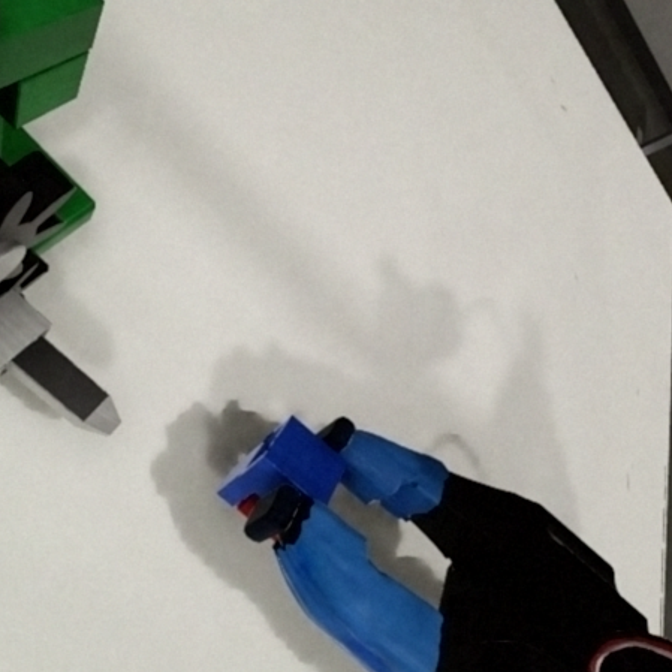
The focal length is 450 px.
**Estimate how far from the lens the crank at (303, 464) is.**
Around 4.6 inches.

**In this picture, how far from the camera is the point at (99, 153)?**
Around 6.0 inches.

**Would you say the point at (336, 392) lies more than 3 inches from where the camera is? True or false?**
True.

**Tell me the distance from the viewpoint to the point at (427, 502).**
Around 5.2 inches.

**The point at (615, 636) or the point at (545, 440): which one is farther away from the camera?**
The point at (545, 440).

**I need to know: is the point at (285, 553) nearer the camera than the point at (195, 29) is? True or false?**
True.

